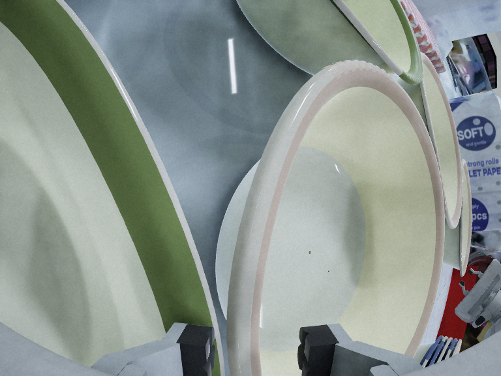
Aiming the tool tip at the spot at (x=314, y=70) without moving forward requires 7.9 centimetres to the right and 22.8 centimetres up.
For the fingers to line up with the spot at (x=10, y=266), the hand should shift 18.3 centimetres to the left.
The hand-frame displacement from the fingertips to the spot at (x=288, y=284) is 4.0 centimetres to the right, 3.7 centimetres down and 18.9 centimetres forward.
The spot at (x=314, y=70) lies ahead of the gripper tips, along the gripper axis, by 18.3 centimetres.
